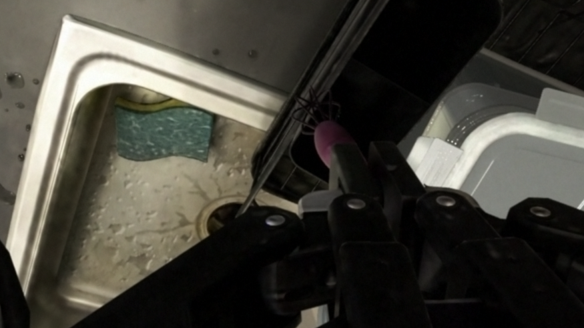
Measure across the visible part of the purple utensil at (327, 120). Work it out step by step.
Actual size ≈ 1.8 cm
Opposite edges: (309, 134), (340, 112)
Size in the image = √((340 - 309)² + (134 - 112)²) = 38 px
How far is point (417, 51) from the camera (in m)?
0.360
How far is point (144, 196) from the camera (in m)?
0.746
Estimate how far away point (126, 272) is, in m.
0.831
